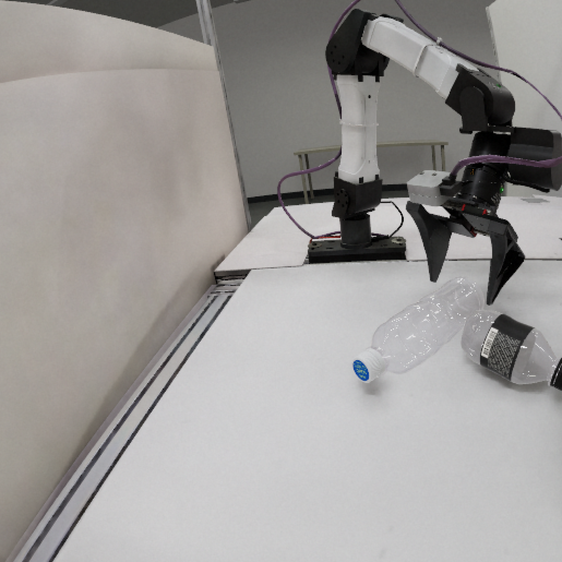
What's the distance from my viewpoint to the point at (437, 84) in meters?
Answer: 0.399 m
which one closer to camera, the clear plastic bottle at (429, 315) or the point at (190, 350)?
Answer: the clear plastic bottle at (429, 315)
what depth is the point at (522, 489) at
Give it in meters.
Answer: 0.213 m
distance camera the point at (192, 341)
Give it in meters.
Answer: 0.537 m
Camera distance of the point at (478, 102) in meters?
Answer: 0.350 m
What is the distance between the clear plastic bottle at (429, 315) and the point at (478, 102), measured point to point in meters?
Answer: 0.263 m
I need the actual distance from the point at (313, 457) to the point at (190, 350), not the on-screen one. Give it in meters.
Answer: 0.289 m
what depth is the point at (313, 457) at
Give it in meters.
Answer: 0.293 m
